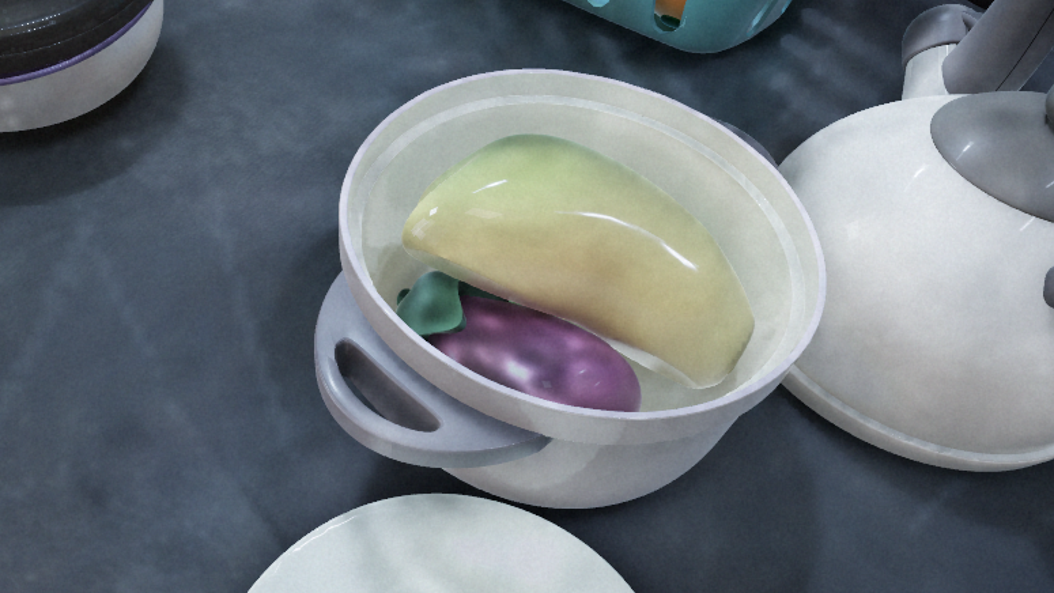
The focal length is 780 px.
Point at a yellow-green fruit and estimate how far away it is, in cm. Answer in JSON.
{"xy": [683, 286], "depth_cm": 18.4}
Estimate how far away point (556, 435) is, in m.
0.161
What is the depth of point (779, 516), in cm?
21.4
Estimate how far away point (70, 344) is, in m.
0.216
